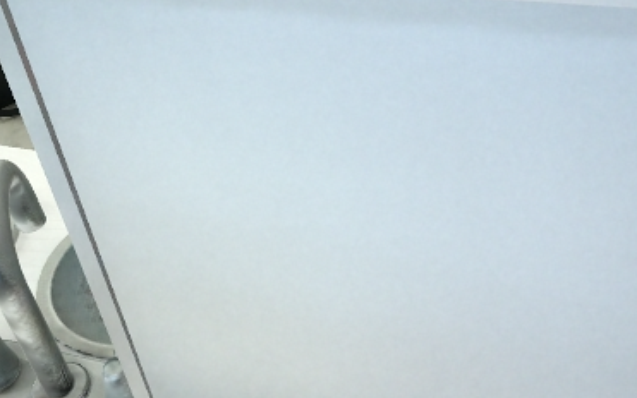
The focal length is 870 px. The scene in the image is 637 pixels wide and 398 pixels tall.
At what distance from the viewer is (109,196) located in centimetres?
29.9

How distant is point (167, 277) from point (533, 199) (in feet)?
0.465

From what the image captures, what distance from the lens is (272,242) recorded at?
0.288m

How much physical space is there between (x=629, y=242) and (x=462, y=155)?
5.1 centimetres

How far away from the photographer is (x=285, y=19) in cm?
22.5

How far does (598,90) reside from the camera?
0.211m

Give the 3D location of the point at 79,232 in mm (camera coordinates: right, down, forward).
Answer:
(-86, 12, 314)

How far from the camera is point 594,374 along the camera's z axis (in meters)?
0.281

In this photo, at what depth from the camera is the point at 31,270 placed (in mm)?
659

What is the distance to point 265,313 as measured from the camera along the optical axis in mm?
315

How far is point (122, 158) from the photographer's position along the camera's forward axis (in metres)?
0.283

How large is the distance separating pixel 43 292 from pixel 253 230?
39.8 centimetres

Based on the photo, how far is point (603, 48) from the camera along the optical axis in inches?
8.00

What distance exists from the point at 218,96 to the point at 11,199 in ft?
1.074

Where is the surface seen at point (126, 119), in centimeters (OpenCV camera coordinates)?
(-6.0, -2.5, 27.0)

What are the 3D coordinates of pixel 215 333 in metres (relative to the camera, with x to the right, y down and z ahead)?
(-0.039, 0.051, 0.334)

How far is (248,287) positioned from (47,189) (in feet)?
1.539

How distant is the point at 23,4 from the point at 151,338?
15.3cm
